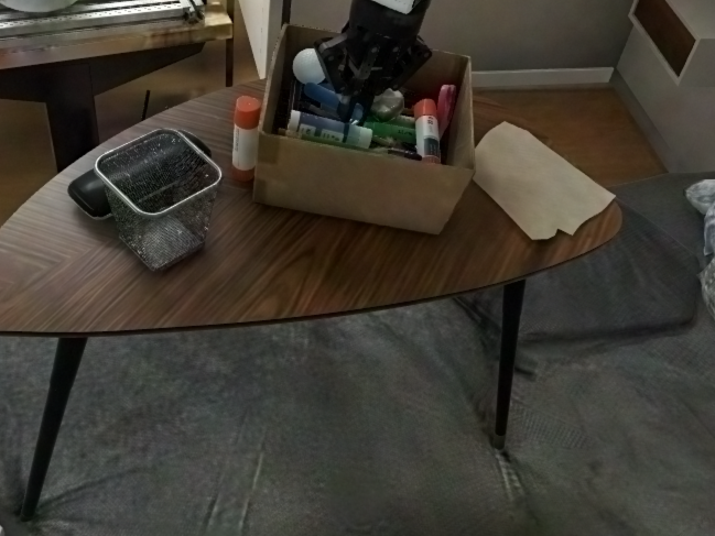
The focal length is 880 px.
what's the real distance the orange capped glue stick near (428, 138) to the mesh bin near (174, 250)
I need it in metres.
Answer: 0.32 metres
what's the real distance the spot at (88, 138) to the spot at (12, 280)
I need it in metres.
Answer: 0.78 metres
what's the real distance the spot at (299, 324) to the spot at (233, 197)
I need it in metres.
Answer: 0.50 metres
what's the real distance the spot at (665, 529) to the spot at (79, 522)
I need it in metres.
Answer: 0.84 metres
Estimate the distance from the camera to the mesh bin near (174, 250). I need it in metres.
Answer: 0.90 metres
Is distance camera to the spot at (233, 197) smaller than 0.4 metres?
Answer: no
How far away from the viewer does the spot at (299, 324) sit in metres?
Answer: 1.47 metres
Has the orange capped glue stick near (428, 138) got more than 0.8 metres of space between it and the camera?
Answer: yes
